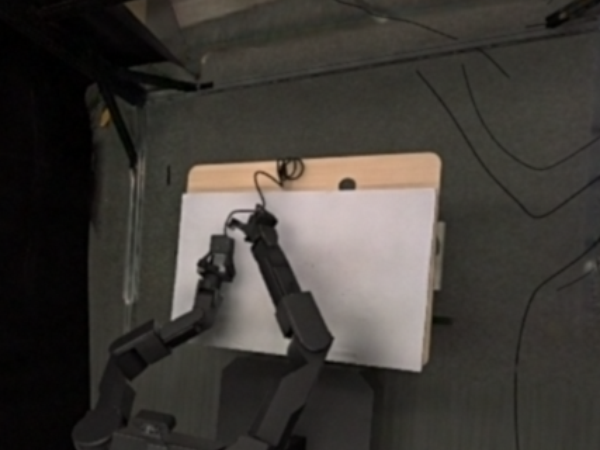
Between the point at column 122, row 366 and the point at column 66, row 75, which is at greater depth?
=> The point at column 66, row 75
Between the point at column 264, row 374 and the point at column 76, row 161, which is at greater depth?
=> The point at column 76, row 161
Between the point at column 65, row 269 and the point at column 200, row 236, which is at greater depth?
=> The point at column 65, row 269
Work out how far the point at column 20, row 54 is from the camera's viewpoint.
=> 2.34 meters
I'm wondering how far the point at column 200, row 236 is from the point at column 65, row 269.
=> 1.09 meters
